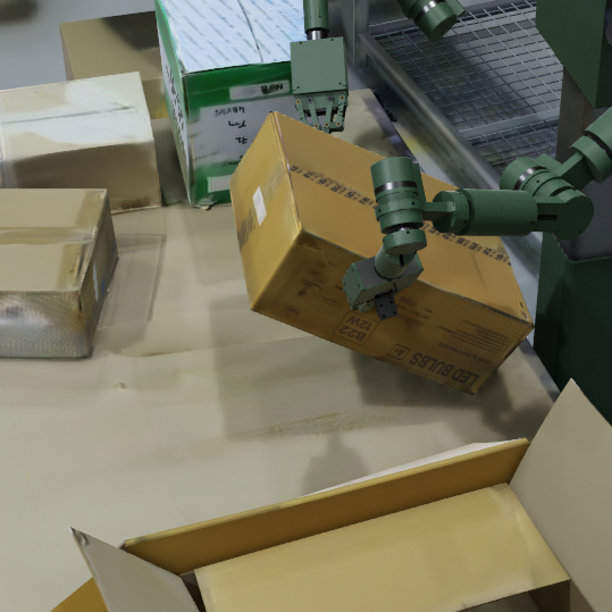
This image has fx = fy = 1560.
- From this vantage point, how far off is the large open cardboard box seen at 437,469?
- approximately 2.08 m
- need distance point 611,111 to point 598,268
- approximately 0.71 m
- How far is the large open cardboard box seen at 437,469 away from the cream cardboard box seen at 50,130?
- approximately 1.20 m
